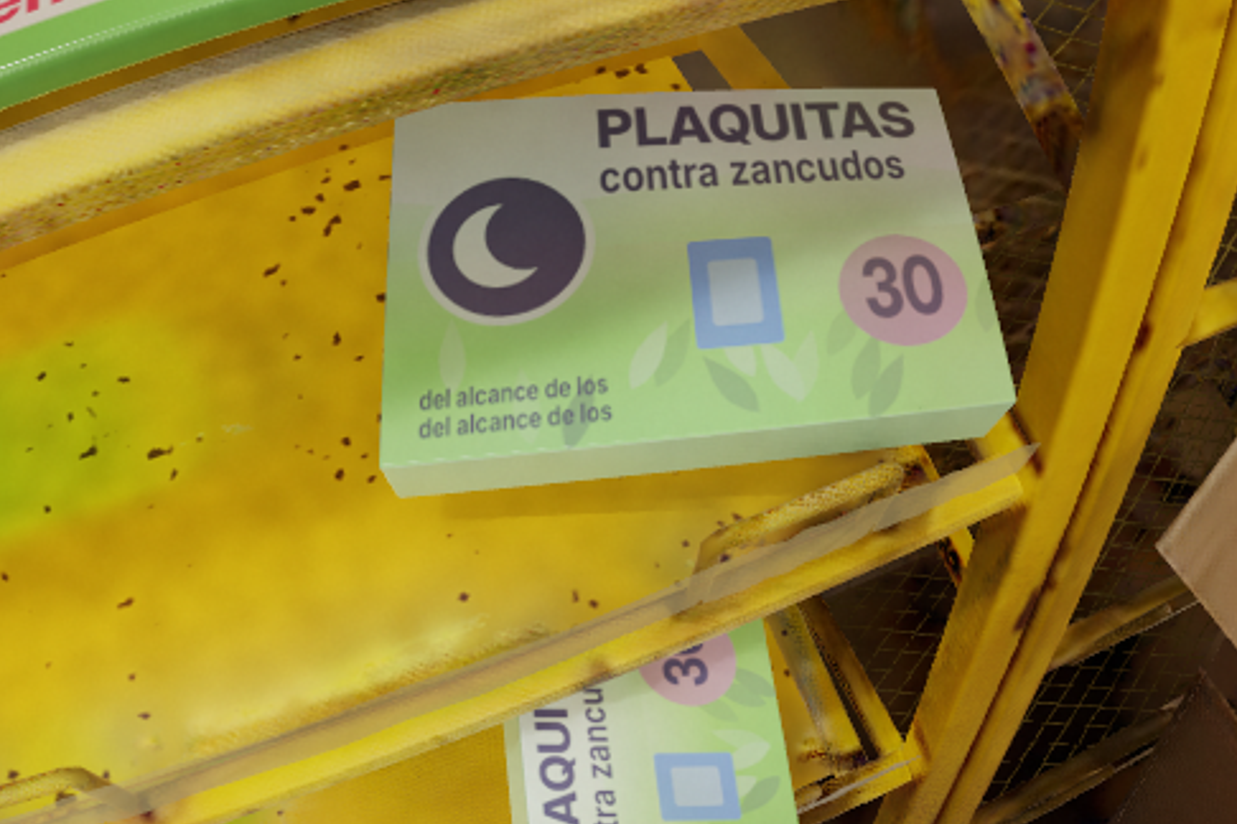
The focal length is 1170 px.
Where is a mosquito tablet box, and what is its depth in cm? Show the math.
Position in the image: (678, 268)
Opposite edges: (384, 304), (979, 246)
Size in the image = sqrt((979 - 384)^2 + (304 - 246)^2) = 598 px
Physical size: about 12.7 cm
Distance = focal length * physical size / size in the image = 1170 * 12.7 / 598 = 24.8 cm
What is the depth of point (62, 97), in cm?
14.0
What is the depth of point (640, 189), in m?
0.248
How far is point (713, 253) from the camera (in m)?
0.241
